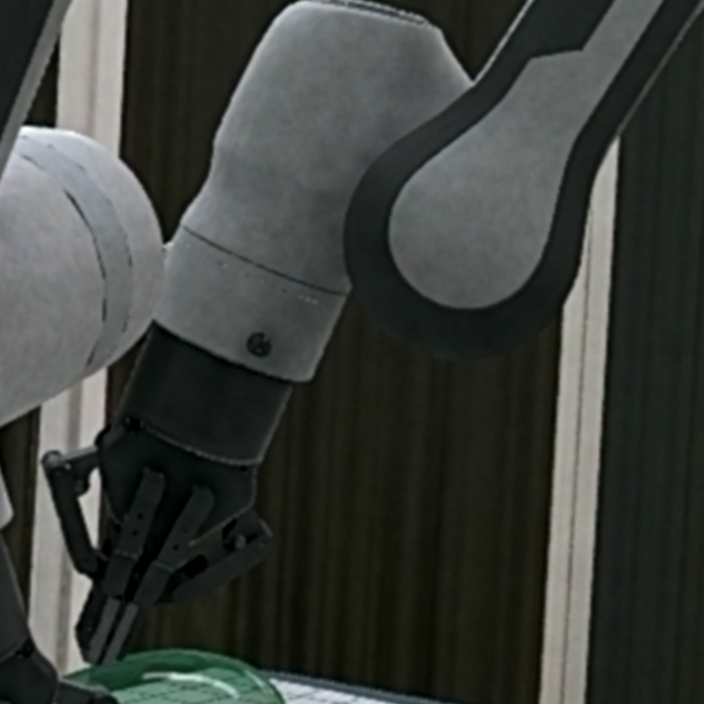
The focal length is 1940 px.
**Can you see whether the point at <143, 546> or the point at <662, 210> is farther from the camera?**
the point at <662, 210>

**Estimate, in the real 3D scene, the distance from the point at <687, 159> to the point at <440, 152>. Measure in metres.**
1.15 m

**Find which of the point at <440, 152> and the point at <687, 159> lies farther from the camera.**
the point at <687, 159>

